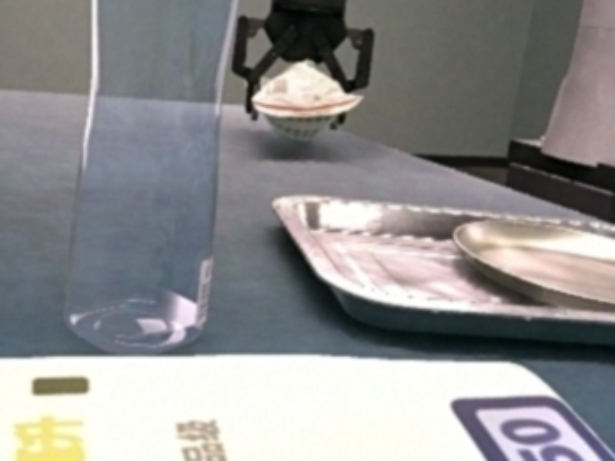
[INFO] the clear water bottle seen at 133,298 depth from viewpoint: 0.262 meters
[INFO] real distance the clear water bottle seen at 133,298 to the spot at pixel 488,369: 0.138 meters
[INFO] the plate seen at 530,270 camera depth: 0.447 meters
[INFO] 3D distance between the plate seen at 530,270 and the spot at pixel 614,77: 0.427 meters
